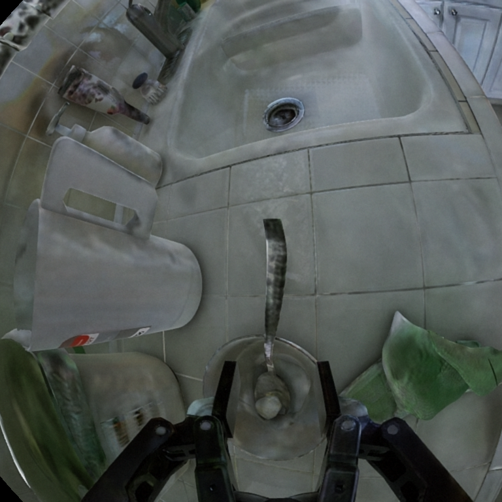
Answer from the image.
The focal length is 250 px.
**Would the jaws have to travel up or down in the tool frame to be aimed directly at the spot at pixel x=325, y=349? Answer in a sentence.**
For pointing at the spot at pixel x=325, y=349, the required vertical shift in the gripper's own frame is down.

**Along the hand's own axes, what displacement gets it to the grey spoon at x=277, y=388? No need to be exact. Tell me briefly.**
Should be 0 cm right, 10 cm down and 7 cm forward.

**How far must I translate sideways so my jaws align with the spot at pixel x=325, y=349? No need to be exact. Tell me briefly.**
5 cm right, more or less.

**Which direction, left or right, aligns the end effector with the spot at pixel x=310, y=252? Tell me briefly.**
Right.

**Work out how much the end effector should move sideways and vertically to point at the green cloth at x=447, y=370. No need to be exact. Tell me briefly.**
About 13 cm right and 3 cm down.

